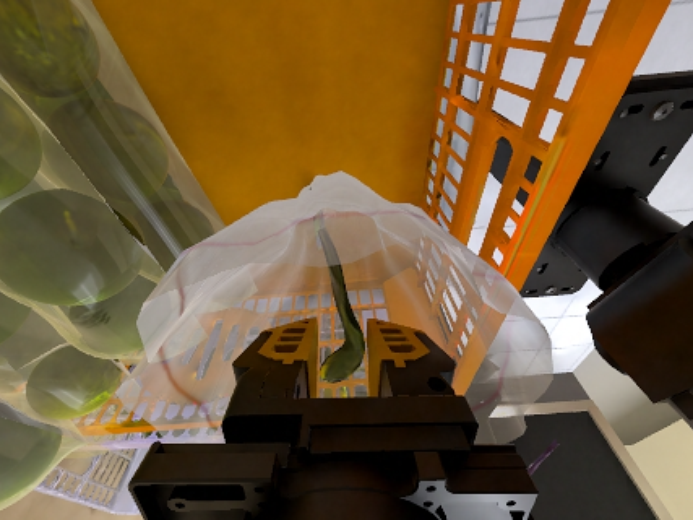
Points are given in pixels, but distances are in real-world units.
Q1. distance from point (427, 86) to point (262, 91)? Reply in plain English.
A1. Roughly 10.5 centimetres.

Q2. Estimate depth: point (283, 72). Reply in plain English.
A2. 17.3 centimetres from the camera.

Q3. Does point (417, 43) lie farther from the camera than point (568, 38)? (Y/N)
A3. Y

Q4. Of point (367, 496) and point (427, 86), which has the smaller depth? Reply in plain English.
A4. Closer: point (367, 496)

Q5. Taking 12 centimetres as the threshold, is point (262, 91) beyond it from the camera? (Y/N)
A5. Y

